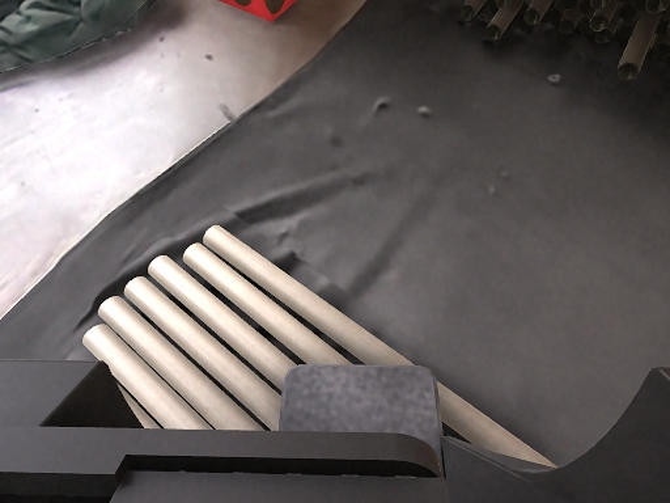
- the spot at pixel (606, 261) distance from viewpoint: 0.223 m
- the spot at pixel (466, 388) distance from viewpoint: 0.192 m
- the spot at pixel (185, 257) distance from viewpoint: 0.217 m
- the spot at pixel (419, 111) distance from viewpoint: 0.283 m
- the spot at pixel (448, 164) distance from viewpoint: 0.259 m
